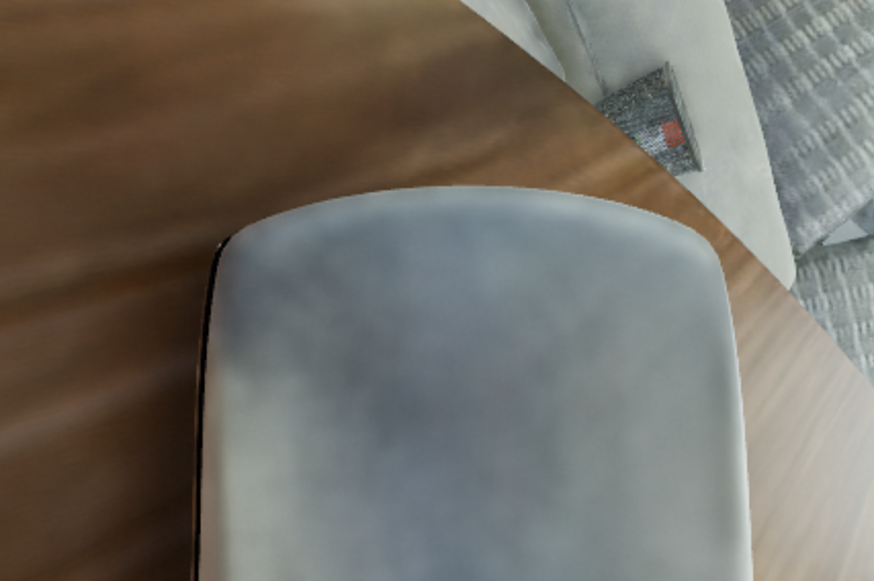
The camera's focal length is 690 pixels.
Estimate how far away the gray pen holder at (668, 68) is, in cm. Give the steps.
True span ≈ 10.5 cm
Opposite edges: (631, 84), (684, 173)
Span in the image = √((684 - 631)² + (173 - 84)²) = 104 px
Depth = focal length · true span / span in the image = 690 · 10.5 / 104 = 69.7 cm
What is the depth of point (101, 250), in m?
0.093
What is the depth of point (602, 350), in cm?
7.2
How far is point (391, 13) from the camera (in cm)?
13.0
